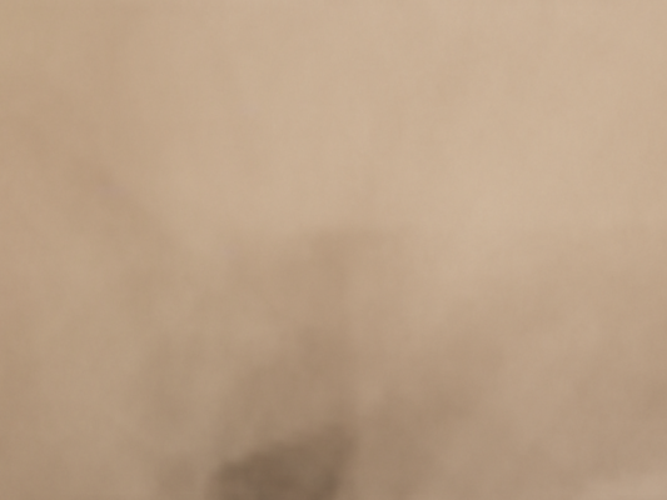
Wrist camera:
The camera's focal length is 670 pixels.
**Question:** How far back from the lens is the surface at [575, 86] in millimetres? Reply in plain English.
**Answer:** About 157 millimetres.

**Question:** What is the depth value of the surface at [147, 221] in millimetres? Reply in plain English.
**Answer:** That's 155 millimetres.

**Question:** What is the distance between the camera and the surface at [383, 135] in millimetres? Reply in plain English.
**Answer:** 156 millimetres, roughly.

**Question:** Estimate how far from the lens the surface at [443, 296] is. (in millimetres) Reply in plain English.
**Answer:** Its depth is about 158 millimetres.

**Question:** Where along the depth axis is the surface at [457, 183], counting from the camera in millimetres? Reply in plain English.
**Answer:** Its depth is about 157 millimetres.

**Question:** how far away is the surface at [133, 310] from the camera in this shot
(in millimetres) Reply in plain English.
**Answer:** The depth is 156 millimetres.

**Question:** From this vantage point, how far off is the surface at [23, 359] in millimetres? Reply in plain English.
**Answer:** I'd say 156 millimetres.

